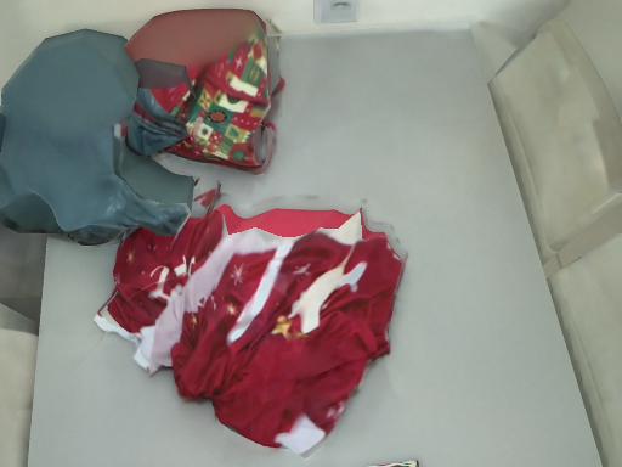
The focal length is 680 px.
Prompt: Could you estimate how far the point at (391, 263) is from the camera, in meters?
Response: 1.30

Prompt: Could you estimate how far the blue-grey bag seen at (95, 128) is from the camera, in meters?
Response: 1.29

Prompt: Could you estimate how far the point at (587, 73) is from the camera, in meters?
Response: 1.39

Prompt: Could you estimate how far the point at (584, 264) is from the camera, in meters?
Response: 1.28

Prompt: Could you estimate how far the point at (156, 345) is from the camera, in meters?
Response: 1.22

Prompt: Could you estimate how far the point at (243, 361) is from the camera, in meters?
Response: 1.16

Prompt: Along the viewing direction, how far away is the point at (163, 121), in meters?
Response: 1.37

